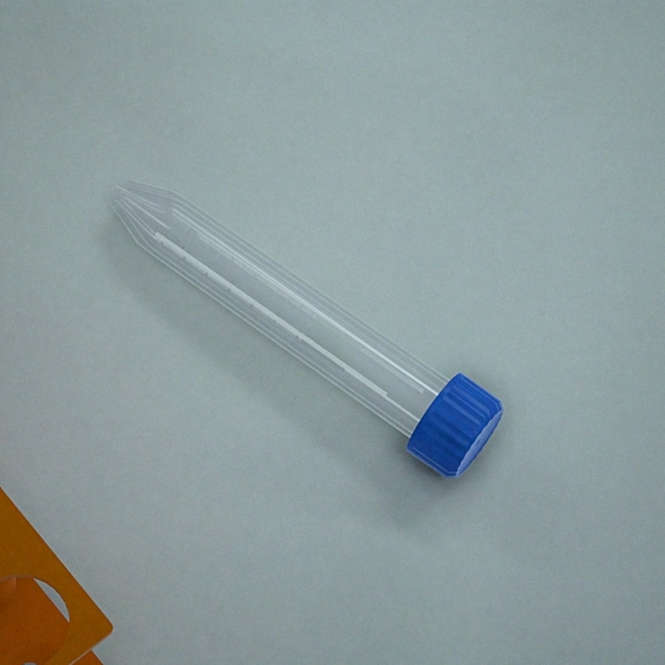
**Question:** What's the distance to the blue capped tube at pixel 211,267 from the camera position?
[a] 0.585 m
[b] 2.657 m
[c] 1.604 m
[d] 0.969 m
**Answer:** [a]

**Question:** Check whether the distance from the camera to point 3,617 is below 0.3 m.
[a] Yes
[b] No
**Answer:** [b]

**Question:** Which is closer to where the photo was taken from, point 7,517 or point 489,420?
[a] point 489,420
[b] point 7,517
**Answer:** [b]

